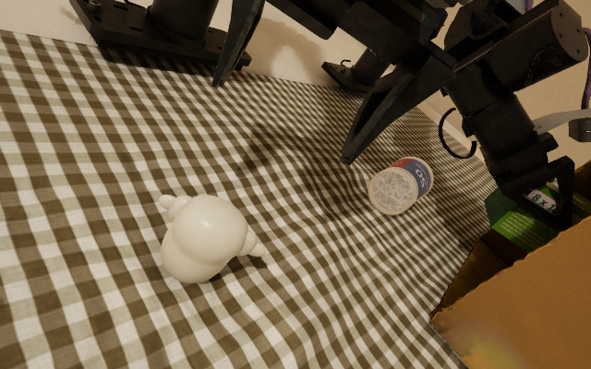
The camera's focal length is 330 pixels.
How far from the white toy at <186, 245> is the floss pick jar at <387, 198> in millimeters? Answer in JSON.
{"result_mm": 289}

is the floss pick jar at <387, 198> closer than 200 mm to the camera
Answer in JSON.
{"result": false}

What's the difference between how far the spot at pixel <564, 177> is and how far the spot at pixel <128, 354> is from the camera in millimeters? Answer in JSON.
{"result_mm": 161}

